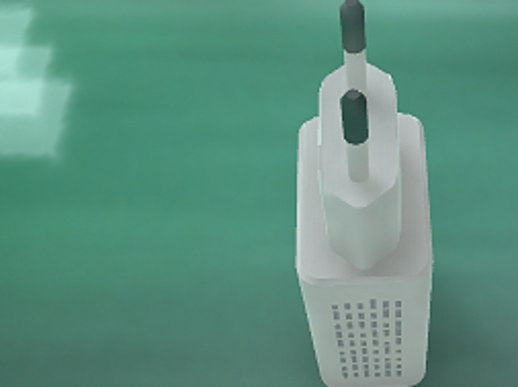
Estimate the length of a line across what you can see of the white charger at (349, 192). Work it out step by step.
Physical span: about 2.5 cm
Edge pixels: (297, 192), (427, 192)
Apparent span = 427 - 297 = 130 px
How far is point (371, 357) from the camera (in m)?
0.175
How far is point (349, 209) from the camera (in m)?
0.132
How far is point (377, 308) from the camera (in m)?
0.155
